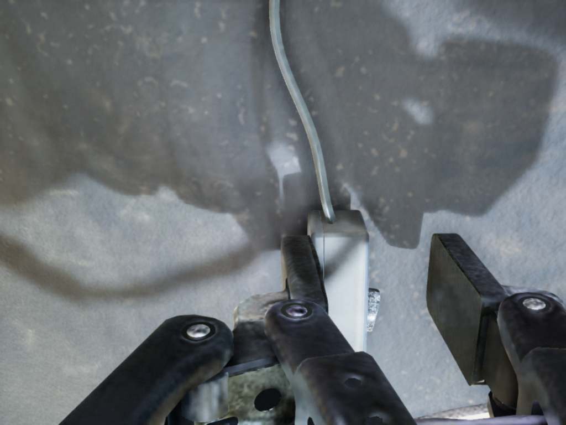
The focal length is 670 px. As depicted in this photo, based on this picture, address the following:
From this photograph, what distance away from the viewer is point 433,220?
187 mm

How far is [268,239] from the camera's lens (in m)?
0.189

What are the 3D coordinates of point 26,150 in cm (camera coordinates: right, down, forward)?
(-7.2, -1.7, 18.6)

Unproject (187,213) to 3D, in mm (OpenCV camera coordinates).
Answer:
(-27, 0, 186)

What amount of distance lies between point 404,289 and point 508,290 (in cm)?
5.6

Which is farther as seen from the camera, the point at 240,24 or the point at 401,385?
the point at 401,385

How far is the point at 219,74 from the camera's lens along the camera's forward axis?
0.174 m

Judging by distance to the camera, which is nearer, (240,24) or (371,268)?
(240,24)

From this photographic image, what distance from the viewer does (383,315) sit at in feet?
0.664

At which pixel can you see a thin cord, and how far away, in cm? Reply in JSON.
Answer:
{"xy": [309, 128], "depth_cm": 16.4}

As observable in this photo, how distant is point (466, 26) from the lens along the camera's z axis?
0.163 metres

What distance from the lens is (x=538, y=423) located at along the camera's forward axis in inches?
3.87

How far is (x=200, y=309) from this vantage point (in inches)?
7.82

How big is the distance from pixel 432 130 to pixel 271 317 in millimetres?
79

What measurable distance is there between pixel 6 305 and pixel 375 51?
0.479 feet

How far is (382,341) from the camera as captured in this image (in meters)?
0.205

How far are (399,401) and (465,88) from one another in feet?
0.331

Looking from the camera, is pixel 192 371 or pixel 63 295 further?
pixel 63 295
